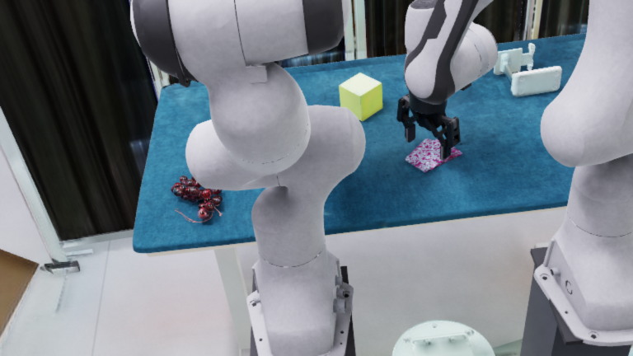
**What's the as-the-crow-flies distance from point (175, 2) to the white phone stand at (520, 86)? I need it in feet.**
4

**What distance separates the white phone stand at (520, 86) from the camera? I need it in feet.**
5

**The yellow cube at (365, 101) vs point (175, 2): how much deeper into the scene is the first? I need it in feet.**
3

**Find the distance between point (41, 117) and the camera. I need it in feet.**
7

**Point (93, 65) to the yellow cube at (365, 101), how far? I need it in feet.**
3

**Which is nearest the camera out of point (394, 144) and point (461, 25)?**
point (461, 25)

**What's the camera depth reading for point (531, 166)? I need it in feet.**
5

